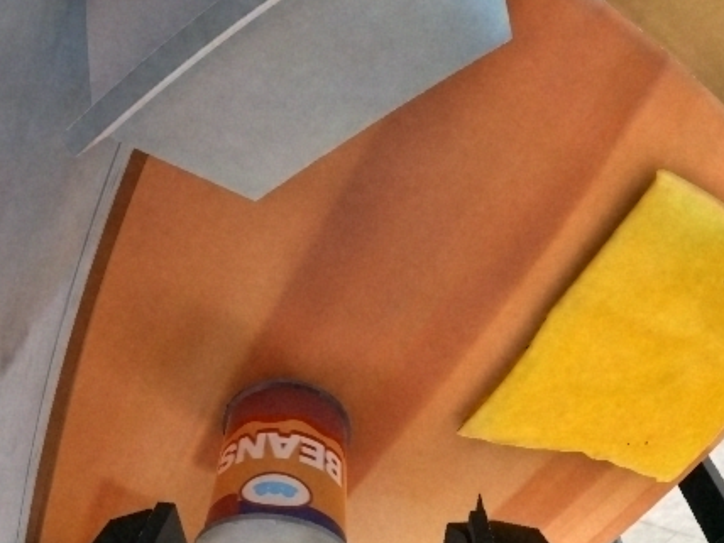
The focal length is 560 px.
1. Tell me how far it is between the yellow cloth seen at x=645, y=335 and the spot at pixel x=288, y=213. Measure in cm. Tell me briefly.
roughly 12 centimetres
2. Tell me how far it is between the spot at pixel x=630, y=361 and the spot at pixel x=400, y=83. Measure in cm. Tell me briefly.
roughly 15 centimetres
3. Tell me how far it is between the spot at pixel x=663, y=198 and the spot at pixel x=345, y=107. Measure in cm. Tell me briefly.
roughly 12 centimetres
4. Tell me how far it is between the spot at pixel x=146, y=332 and the spot at pixel x=148, y=197. Measure in cm. Tell me briefly.
roughly 5 centimetres
